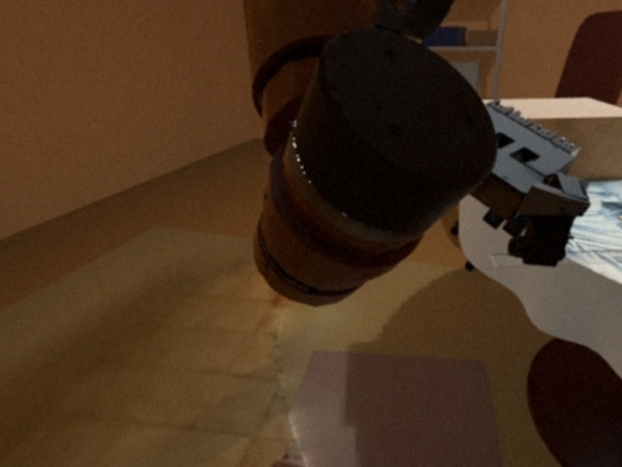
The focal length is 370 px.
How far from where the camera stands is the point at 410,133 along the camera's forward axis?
0.121 m

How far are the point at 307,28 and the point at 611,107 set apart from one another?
0.749 meters

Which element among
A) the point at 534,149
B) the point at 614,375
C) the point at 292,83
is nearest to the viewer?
the point at 292,83

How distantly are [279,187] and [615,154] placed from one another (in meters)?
0.712

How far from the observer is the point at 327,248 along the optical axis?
167mm

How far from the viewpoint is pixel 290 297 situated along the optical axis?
226mm

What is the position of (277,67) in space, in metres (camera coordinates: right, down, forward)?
(-0.015, -0.090, 0.206)

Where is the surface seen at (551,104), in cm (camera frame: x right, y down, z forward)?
(50.1, -27.3, 66.6)

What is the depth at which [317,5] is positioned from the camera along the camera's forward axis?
0.641 feet

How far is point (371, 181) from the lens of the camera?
4.77 inches

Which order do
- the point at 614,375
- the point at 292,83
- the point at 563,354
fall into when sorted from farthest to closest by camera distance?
the point at 563,354 > the point at 614,375 > the point at 292,83

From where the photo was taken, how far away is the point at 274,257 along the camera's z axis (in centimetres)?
20.5

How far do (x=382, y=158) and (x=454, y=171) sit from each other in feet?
0.092

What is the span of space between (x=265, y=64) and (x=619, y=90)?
1.595 meters

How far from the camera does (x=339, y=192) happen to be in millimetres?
134

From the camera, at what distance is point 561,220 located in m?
0.270

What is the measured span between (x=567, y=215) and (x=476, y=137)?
20.2 cm

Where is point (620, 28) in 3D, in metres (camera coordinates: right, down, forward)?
(1.177, -0.794, 1.146)

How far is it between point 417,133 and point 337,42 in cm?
4.3

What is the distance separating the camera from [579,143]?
57.2 centimetres

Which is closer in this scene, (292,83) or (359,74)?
(359,74)

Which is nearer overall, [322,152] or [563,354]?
[322,152]

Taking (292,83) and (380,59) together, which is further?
(292,83)
